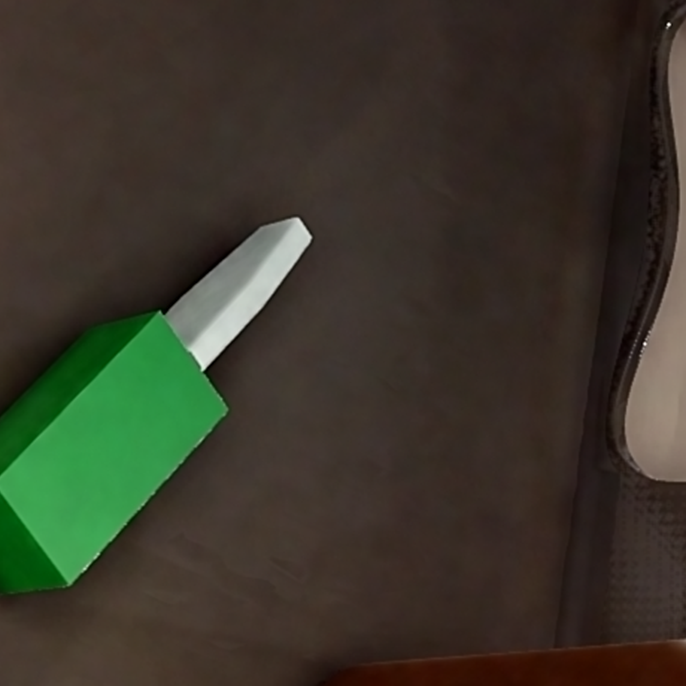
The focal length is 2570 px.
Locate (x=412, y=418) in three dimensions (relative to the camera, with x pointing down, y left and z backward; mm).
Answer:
(11, -10, -367)

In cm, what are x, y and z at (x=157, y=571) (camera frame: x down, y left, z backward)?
(3.0, 2.4, -33.1)

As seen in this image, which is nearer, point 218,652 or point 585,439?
point 218,652

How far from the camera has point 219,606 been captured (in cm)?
33.8

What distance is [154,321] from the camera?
1.039 ft

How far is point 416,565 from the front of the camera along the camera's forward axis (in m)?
0.36

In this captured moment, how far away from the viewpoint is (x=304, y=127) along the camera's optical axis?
36.0 cm

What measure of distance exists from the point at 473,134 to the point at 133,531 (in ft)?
0.29

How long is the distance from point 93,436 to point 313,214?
0.210ft

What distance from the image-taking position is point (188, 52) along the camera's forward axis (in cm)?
34.7

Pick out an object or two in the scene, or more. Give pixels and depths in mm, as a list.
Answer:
- green block [79,430]: 307 mm

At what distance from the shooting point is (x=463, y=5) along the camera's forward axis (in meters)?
0.39

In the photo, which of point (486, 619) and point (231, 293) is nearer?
point (231, 293)

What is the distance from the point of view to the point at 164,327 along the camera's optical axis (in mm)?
318

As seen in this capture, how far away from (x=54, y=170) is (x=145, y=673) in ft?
0.21

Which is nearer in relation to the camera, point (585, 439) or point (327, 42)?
point (327, 42)

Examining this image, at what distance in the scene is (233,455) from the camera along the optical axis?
13.50 inches

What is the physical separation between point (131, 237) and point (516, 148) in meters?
0.08
